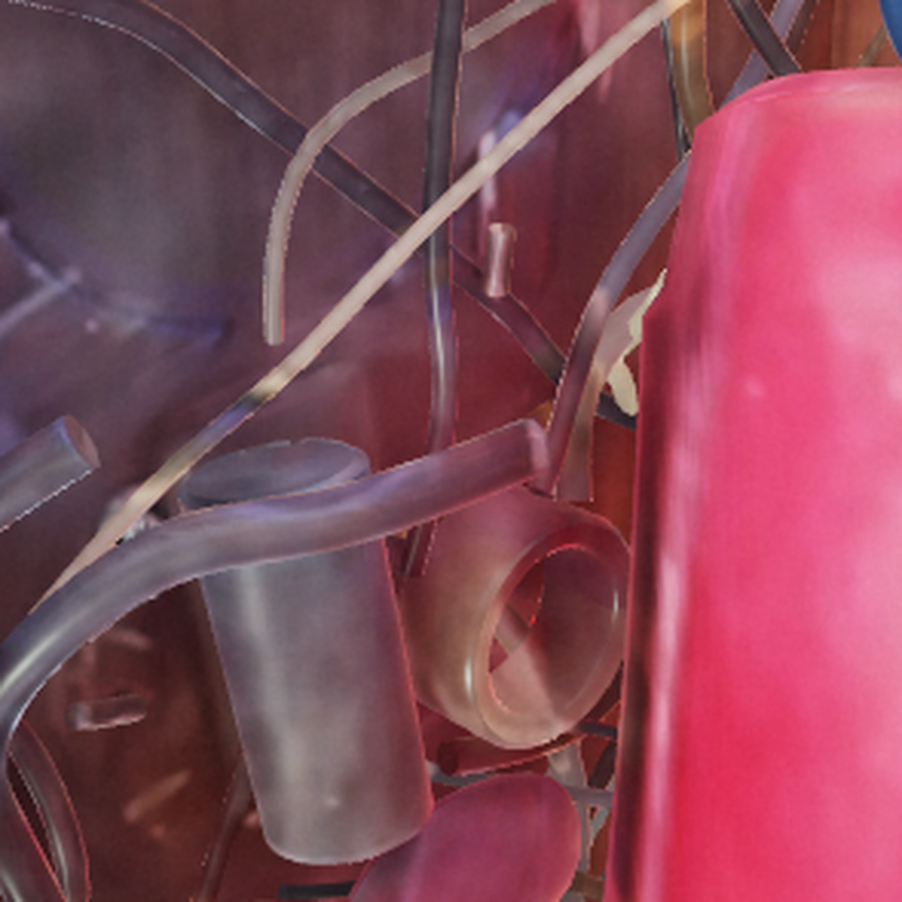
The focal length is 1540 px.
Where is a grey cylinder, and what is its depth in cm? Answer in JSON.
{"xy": [325, 744], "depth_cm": 18.7}
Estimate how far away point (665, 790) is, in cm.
15.5
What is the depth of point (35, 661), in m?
0.15
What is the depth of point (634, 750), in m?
0.16
